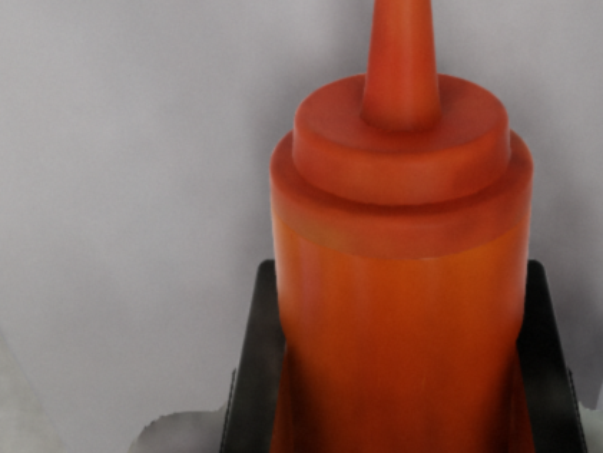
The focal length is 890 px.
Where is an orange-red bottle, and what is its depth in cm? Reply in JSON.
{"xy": [443, 323], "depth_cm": 11.1}
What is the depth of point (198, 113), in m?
0.16
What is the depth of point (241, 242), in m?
0.17
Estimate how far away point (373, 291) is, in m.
0.11
